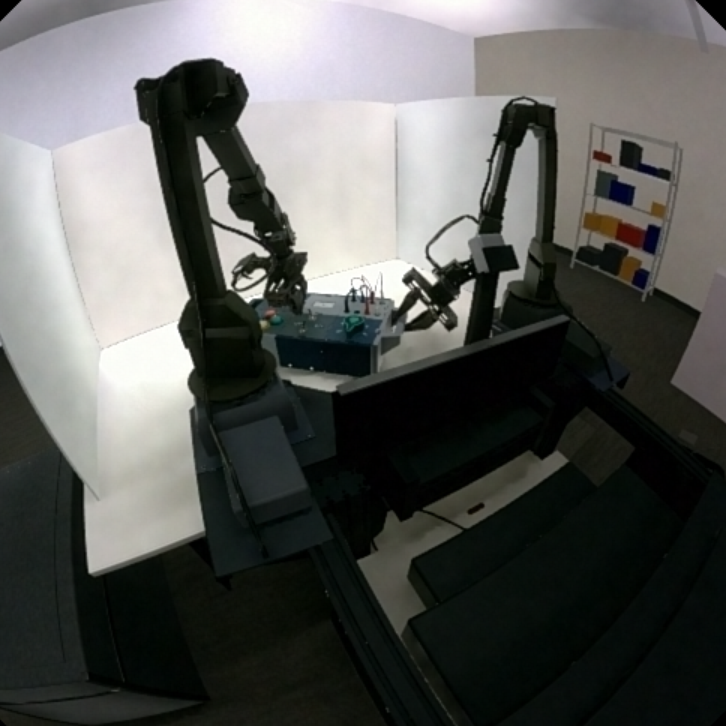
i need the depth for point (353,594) About 0.268 m.
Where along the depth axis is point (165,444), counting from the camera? Point (165,444) sits about 0.554 m away.
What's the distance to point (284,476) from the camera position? Its depth is about 0.333 m.
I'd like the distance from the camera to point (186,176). About 0.269 m.
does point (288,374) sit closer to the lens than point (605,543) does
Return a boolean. False
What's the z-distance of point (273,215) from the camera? 0.513 m from the camera.
